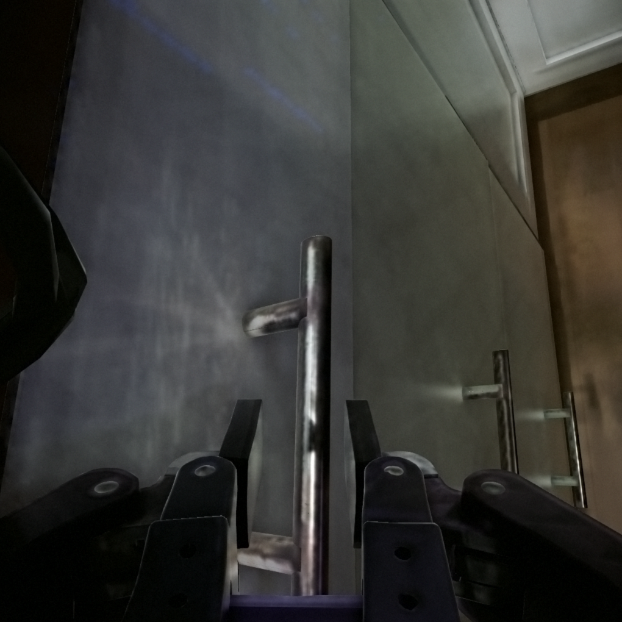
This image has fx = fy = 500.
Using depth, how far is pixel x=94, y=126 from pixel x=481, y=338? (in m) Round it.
0.36 meters
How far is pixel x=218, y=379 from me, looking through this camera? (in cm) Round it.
17 centimeters
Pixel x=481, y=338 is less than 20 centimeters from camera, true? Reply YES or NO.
NO
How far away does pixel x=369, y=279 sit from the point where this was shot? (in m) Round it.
0.27 meters
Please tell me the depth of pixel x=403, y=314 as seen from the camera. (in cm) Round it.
30 centimeters
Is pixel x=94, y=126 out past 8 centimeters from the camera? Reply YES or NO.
YES
